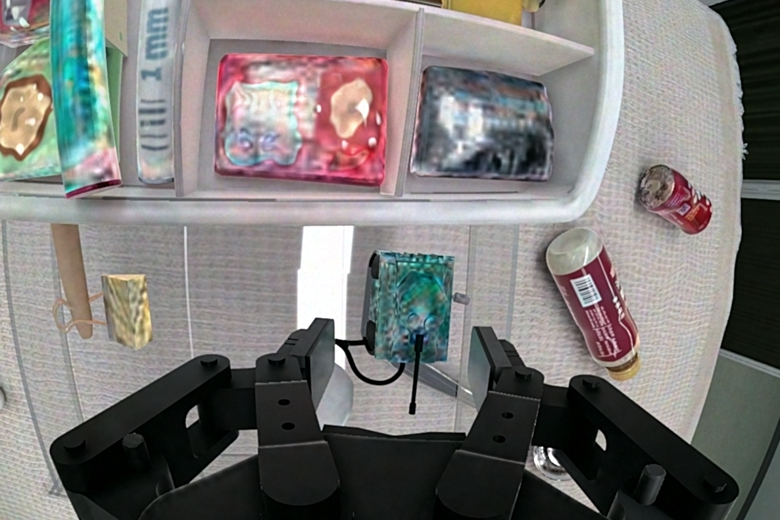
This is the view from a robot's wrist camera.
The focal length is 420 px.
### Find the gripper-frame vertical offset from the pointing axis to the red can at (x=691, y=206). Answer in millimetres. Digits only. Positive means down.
-41

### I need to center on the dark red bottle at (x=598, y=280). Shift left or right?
right

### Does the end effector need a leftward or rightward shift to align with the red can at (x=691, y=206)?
right

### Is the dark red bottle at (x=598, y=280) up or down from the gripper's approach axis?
down

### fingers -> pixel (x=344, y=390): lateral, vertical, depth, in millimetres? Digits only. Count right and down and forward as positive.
-24, +22, +6

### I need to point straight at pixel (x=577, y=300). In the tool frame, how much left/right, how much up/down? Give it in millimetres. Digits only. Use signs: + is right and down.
+148, +43

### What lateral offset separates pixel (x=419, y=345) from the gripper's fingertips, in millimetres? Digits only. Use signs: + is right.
+7

